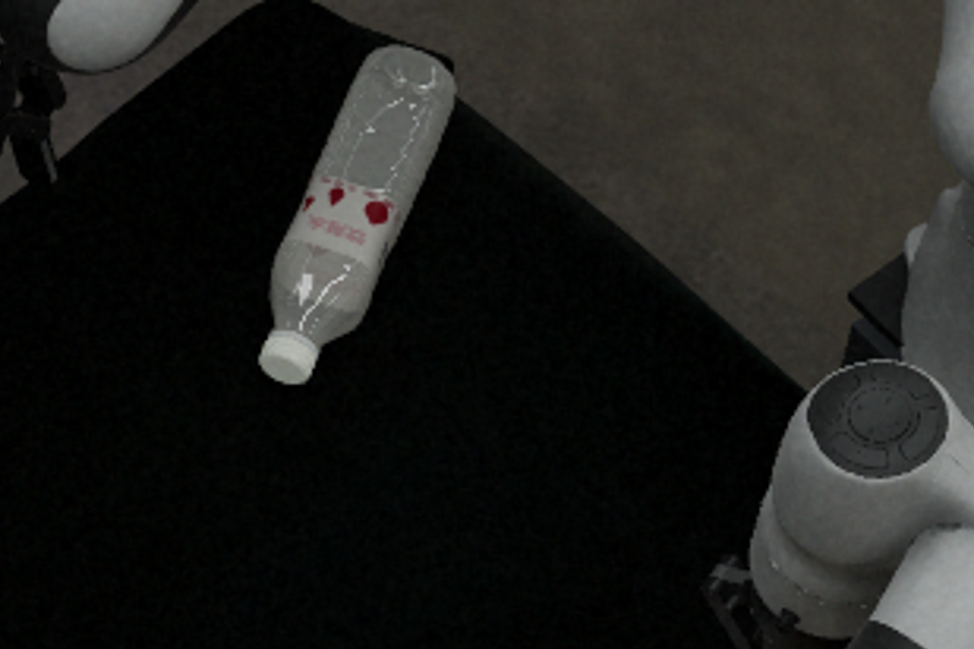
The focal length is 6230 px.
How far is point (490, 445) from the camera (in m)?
3.665
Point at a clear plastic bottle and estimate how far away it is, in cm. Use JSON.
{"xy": [392, 114], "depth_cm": 370.3}
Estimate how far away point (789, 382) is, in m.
3.711
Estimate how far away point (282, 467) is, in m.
3.641
